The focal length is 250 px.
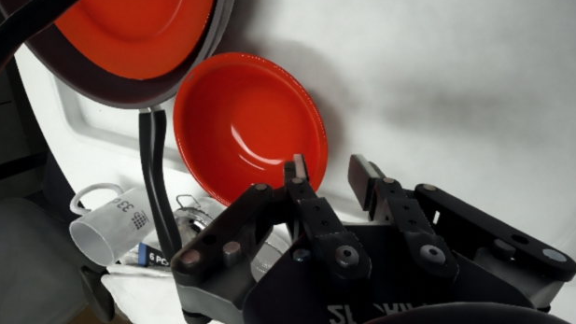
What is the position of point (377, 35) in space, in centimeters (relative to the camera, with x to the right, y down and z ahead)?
(7.7, -10.9, 21.2)

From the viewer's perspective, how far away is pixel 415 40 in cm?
20.4

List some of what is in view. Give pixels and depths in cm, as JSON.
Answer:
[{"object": "mug", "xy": [134, 219], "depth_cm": 37.3}]

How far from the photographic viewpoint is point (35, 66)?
38.8 centimetres

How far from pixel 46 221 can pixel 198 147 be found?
122.5 cm

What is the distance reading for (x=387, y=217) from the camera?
0.103 meters

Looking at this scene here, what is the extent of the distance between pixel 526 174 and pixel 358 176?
0.582ft

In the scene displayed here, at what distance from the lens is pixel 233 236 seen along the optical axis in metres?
0.090

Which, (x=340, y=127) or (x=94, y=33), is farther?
(x=94, y=33)

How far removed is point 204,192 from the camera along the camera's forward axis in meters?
0.372

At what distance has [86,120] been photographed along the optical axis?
0.385 metres

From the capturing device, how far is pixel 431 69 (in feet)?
0.684

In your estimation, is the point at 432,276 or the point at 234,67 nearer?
the point at 432,276

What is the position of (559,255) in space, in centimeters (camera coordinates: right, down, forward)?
(9.1, 3.1, 8.2)

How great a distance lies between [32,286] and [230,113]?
3.996 feet

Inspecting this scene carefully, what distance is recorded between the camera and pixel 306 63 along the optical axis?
24.2 cm

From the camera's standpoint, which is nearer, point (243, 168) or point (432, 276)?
point (432, 276)

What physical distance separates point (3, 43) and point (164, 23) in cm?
23.8
